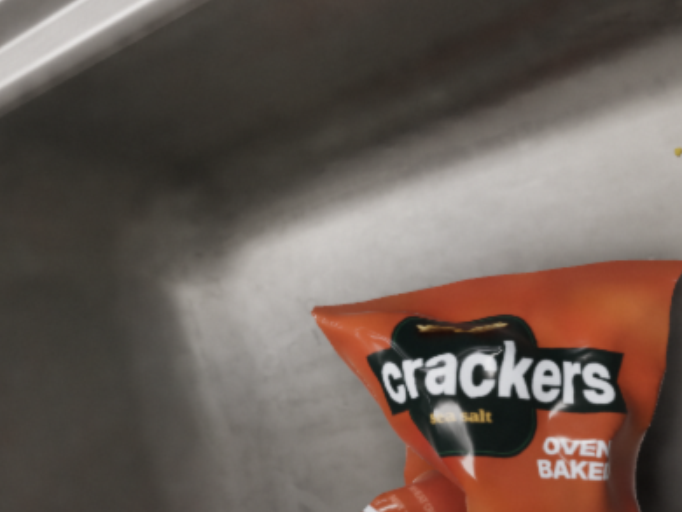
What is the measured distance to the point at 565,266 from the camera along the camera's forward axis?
291 millimetres

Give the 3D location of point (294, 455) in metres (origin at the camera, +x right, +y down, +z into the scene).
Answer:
(-0.021, 0.089, 0.354)

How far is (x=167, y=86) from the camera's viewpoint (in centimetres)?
27.2

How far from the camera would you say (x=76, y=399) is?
0.33 meters

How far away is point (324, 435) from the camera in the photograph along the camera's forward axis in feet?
1.14

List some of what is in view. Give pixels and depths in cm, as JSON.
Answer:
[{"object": "red snack bag", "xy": [551, 427], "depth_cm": 24.8}]

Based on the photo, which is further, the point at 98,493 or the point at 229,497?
the point at 229,497

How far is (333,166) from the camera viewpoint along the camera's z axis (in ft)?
1.09

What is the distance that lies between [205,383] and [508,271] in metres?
0.15

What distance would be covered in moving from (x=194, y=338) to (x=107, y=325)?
39 mm

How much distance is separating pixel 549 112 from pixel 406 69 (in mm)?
55

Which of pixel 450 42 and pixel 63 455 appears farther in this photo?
pixel 63 455

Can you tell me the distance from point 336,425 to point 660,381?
143mm

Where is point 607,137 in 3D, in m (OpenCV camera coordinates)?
(0.095, -0.042, 0.281)

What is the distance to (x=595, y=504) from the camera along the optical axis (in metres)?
0.24

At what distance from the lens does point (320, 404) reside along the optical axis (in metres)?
0.35

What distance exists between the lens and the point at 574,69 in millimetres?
279

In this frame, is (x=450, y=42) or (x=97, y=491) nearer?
(x=450, y=42)
